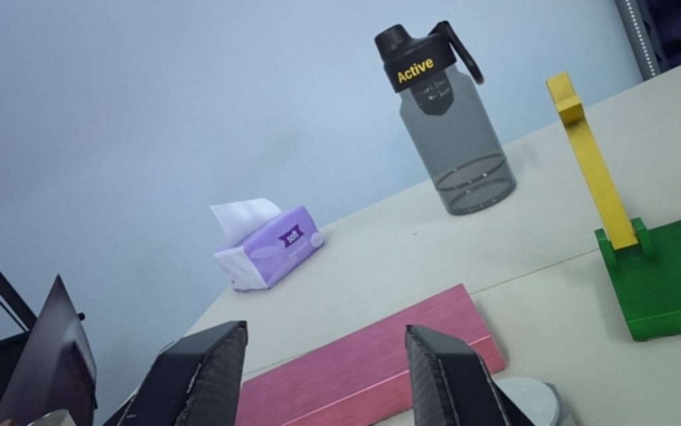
The up/down move of the end effector in its own frame that lines it up with point (340, 351) is 12 centimetres down.
Ignoring sideways offset, the clear grey water bottle at (459, 161) is ahead of the fingertips along the tool axis by 37 centimetres.
To line the gripper up with the press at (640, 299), it needs to move 15 centimetres to the right.
Along where the gripper points, the separation between its tips and the press is 11 centimetres.
Checking point (434, 237) against point (680, 251), the one nearer my gripper is point (680, 251).
